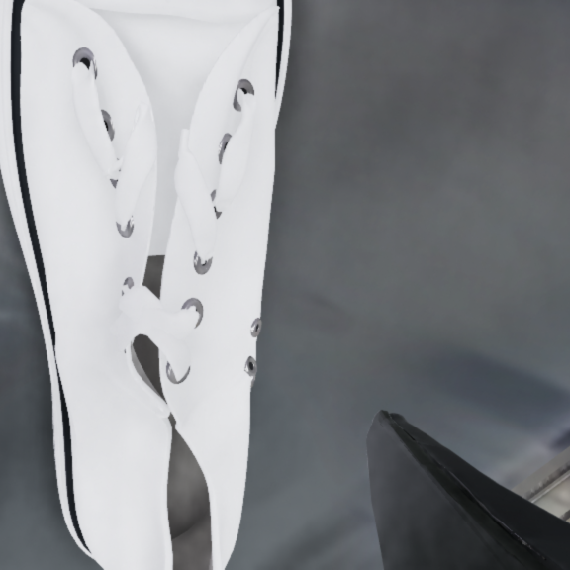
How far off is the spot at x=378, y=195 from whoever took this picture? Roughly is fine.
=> That's 27 cm.
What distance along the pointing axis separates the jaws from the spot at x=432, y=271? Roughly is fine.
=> 13 cm.
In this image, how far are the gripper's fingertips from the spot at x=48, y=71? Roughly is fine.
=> The fingertips are 10 cm from the spot at x=48, y=71.
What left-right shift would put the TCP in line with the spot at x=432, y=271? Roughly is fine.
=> 10 cm right, roughly.
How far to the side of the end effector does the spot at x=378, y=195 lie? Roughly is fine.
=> 7 cm right, roughly.
